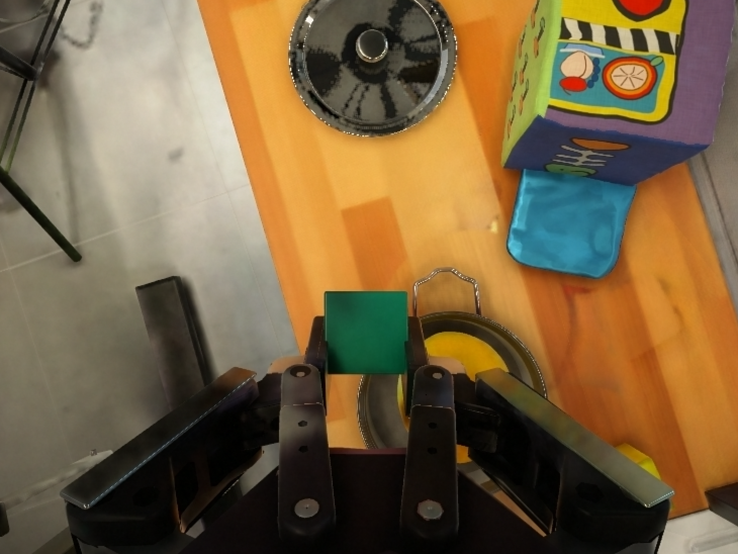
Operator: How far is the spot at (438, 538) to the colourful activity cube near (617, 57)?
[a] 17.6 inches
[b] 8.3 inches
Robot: b
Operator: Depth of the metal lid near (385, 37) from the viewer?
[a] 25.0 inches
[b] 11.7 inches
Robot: b
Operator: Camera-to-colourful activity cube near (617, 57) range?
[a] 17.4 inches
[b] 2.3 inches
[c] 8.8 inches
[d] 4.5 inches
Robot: c
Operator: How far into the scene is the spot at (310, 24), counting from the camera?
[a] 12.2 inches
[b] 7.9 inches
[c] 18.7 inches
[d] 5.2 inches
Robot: a
